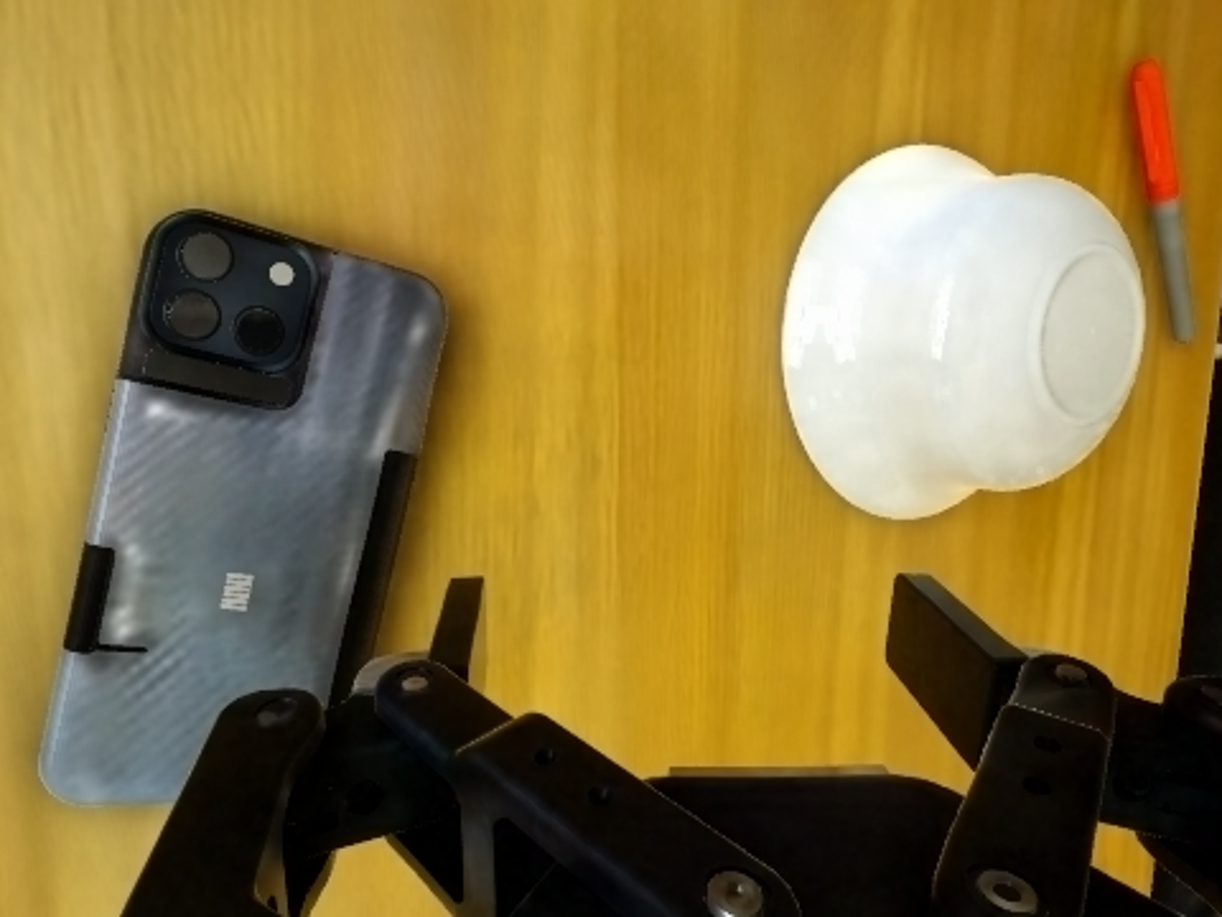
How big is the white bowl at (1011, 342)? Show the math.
Actual size ≈ 12.9 cm
Edge pixels: (912, 519), (1003, 175)
Size in pixels = sqrt((1003 - 912)^2 + (519 - 175)^2) = 356 px
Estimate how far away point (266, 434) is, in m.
0.18
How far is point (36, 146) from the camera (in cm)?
16.9
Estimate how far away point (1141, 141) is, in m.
0.34
